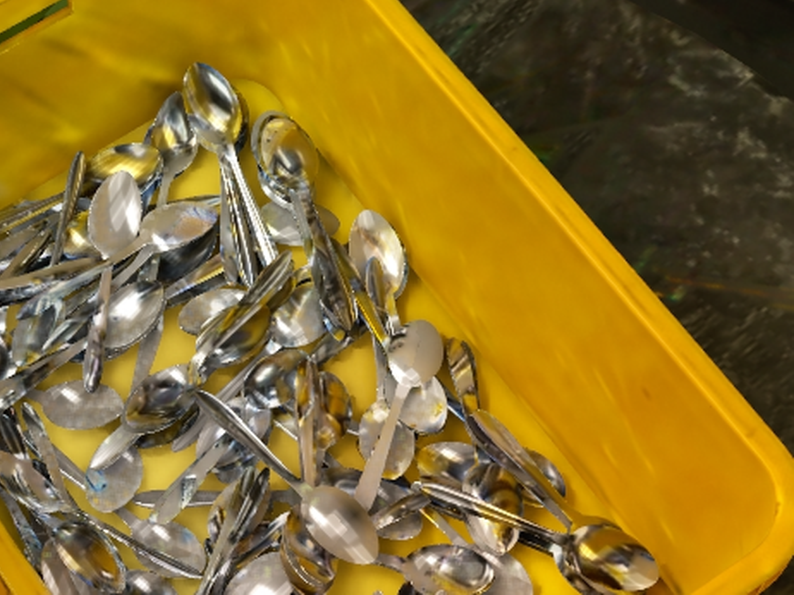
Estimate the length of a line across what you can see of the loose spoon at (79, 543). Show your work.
Actual size ≈ 7.6 cm
Edges: (50, 514), (123, 587)
Apparent size = √((123 − 50)² + (587 − 514)²) = 103 px
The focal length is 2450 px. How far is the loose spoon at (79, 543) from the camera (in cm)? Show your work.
Distance from the camera = focal length × actual size ÷ apparent size = 2450 × 7.6 ÷ 103 = 180.8 cm
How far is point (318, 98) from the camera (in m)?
1.86
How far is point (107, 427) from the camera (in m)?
1.80
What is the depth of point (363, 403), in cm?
181.1
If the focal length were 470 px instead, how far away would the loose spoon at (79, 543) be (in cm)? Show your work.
Distance from the camera = focal length × actual size ÷ apparent size = 470 × 7.6 ÷ 103 = 34.7 cm
